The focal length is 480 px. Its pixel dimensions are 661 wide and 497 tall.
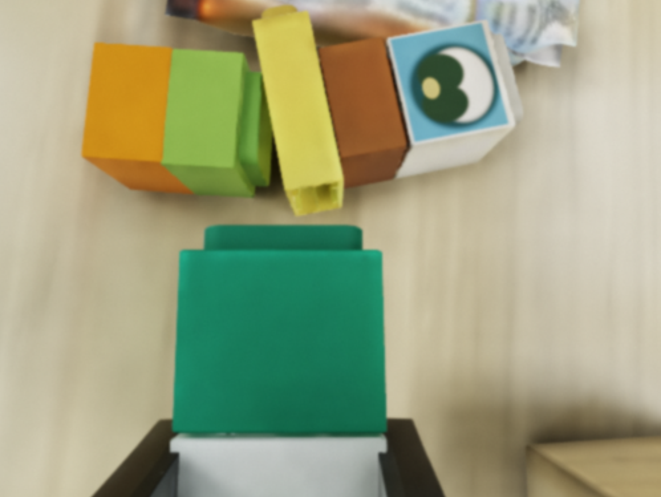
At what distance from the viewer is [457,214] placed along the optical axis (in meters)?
0.158

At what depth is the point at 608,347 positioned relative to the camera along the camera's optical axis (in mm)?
152

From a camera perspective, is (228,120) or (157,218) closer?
(228,120)

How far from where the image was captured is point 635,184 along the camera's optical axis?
15.9cm

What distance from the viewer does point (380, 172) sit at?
0.147 metres

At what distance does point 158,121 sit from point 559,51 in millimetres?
125

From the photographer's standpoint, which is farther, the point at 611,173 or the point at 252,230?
the point at 611,173

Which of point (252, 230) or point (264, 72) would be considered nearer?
point (252, 230)

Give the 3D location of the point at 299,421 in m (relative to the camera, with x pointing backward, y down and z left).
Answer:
(-0.071, 0.025, 0.005)

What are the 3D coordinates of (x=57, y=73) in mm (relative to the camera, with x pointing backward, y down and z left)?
(-166, -60, 93)

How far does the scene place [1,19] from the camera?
0.554 feet

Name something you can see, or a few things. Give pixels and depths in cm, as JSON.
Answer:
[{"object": "narrow yellow brick", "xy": [300, 125], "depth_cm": 12.9}]

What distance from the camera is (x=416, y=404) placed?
149mm

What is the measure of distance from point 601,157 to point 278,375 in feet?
0.464

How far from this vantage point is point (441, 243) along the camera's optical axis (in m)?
0.157

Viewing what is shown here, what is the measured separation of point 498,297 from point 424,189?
0.042m

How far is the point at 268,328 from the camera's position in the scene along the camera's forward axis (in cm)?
7.3

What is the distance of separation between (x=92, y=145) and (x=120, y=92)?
0.053ft
